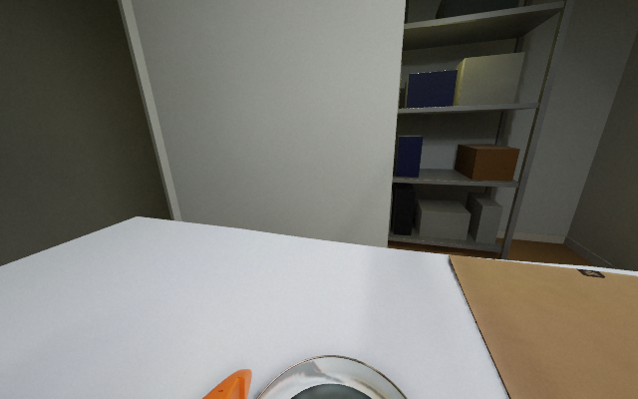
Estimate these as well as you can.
(1) Report the depth value at pixel (330, 262).
[A] 15.0 inches
[B] 8.6 inches
Solution: B
(2) Report the depth value at pixel (465, 381).
[A] 0.8 inches
[B] 1.5 inches
[C] 2.6 inches
[D] 4.6 inches
Solution: D
(3) Report the depth value at pixel (21, 85).
[A] 106.6 inches
[B] 167.6 inches
[C] 67.7 inches
[D] 43.0 inches
Solution: D
(4) Report the depth value at pixel (499, 13).
[A] 193.9 inches
[B] 42.7 inches
[C] 20.0 inches
[D] 91.0 inches
Solution: B
(5) Report the depth value at pixel (378, 301).
[A] 11.7 inches
[B] 6.7 inches
Solution: B
(6) Report the depth value at pixel (101, 200).
[A] 118.2 inches
[B] 56.3 inches
Solution: B
(7) Estimate the camera's range to pixel (53, 382).
[A] 4.8 inches
[B] 8.2 inches
[C] 14.0 inches
Solution: A
(8) Taking depth into account, what's the distance between pixel (21, 85) and pixel (378, 301)?
[A] 73.1 inches
[B] 141.7 inches
[C] 37.7 inches
Solution: A
